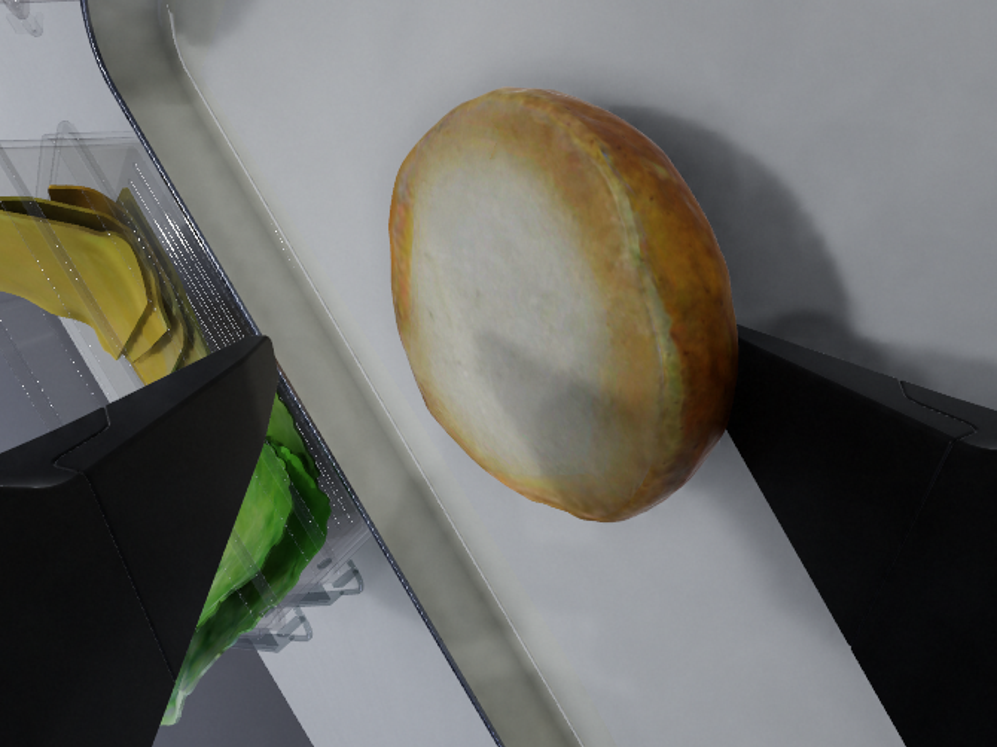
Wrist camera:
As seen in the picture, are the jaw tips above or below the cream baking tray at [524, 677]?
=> above
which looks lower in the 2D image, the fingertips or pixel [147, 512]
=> pixel [147, 512]
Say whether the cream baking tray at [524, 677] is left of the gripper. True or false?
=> false
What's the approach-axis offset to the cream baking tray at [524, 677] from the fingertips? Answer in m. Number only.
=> 0.032
